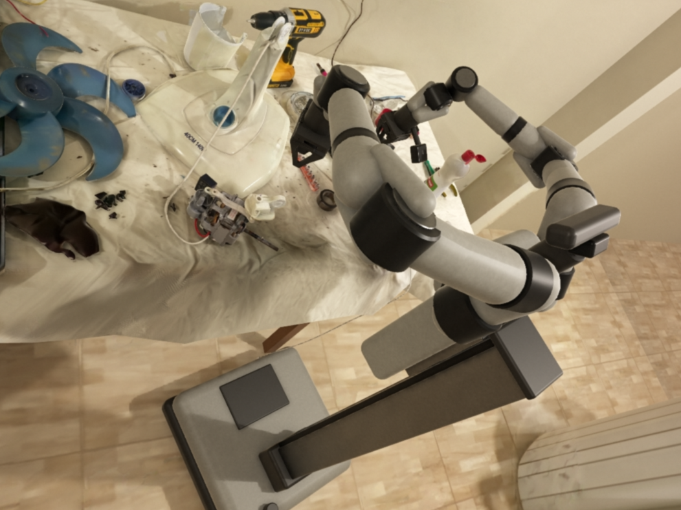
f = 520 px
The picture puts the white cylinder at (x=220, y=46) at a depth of 116.9 centimetres.
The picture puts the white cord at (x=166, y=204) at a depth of 102.4 centimetres.
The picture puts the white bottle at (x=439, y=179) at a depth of 130.7 centimetres.
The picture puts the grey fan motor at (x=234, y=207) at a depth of 99.0 centimetres.
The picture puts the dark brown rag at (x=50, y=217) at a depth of 87.3 centimetres.
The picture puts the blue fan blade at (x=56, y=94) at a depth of 97.4 centimetres.
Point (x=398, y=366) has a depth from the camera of 103.4 centimetres.
